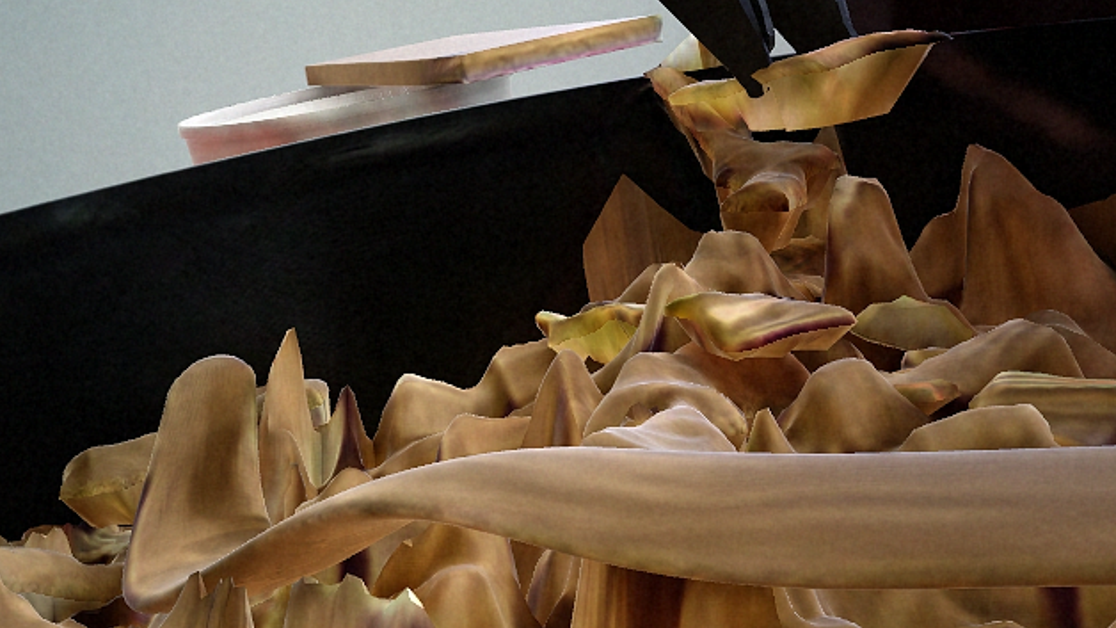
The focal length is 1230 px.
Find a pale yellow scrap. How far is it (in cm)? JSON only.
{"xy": [869, 89], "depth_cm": 17.3}
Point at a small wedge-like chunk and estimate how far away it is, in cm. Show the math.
Position in the image: (773, 333)
Endpoints: (680, 324), (847, 331)
Span in the image = √((847 - 680)² + (331 - 324)²) = 167 px
True span ≈ 2.6 cm
Depth = focal length × true span / span in the image = 1230 × 2.6 / 167 = 19.1 cm
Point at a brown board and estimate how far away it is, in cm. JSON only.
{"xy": [468, 64], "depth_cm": 93.8}
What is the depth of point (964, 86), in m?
0.26
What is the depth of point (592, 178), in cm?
29.5
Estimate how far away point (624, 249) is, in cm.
29.6
